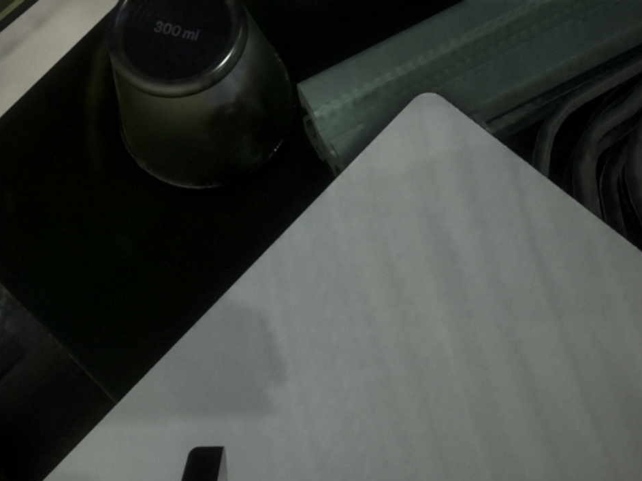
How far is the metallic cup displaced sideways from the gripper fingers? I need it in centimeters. Left by 6.4 centimeters
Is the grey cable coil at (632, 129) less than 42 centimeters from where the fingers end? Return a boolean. True
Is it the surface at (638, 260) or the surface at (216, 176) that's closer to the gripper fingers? The surface at (638, 260)
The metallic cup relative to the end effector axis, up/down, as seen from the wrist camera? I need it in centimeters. Up by 7.5 centimeters
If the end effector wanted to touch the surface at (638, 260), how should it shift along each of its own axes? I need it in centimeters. Right by 6.7 centimeters, up by 1.8 centimeters, forward by 9.6 centimeters
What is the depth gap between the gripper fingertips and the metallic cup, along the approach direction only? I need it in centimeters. About 13.9 centimeters
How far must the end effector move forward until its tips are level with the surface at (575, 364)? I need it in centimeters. About 8.5 centimeters
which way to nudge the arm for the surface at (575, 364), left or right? Right
